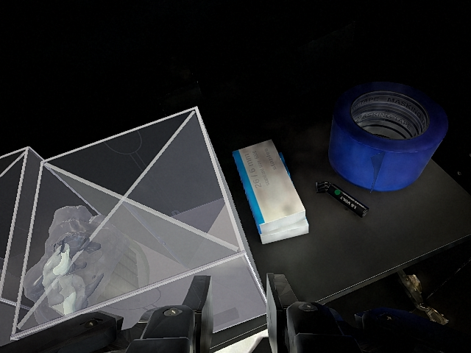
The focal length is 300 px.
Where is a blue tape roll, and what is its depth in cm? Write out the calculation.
Location: (378, 106)
Edges: (349, 183), (411, 86)
Apparent span = sqrt((411 - 349)^2 + (183 - 86)^2) = 115 px
True span: about 13.0 cm
Depth = focal length * true span / apparent span = 300 * 13.0 / 115 = 33.9 cm
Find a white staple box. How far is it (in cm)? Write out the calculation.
Location: (266, 236)
Edges: (262, 241), (308, 224)
Apparent span = sqrt((308 - 262)^2 + (241 - 224)^2) = 49 px
True span: about 5.5 cm
Depth = focal length * true span / apparent span = 300 * 5.5 / 49 = 33.7 cm
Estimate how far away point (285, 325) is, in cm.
8.4
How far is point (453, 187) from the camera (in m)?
0.343
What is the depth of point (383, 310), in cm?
7.9
